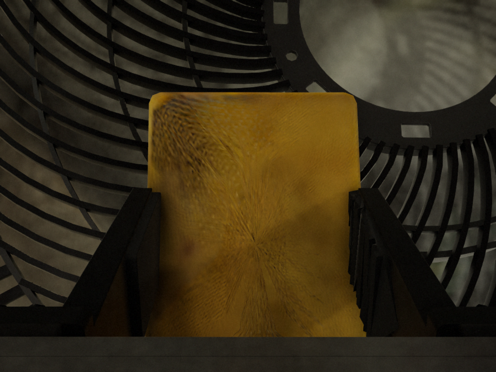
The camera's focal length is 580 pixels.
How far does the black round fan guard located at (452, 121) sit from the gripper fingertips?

~11.0 cm.

